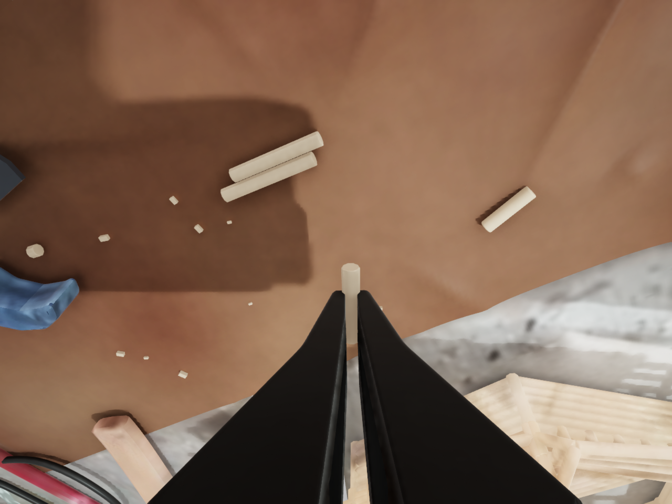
**Question:** Looking down the gripper's axis, how far ahead of the tips is the blue pipe cutter at <17, 305>?
**Answer:** I'd say 0.022 metres.

**Question:** how far from the red thin stick at <33, 476> are the gripper tips right now
**Answer:** Something like 0.250 metres.

**Question:** How far laterally do the gripper fingers have to travel to be aligned with the blue pipe cutter at <17, 305>?
**Answer:** I'd say 0.117 metres left.

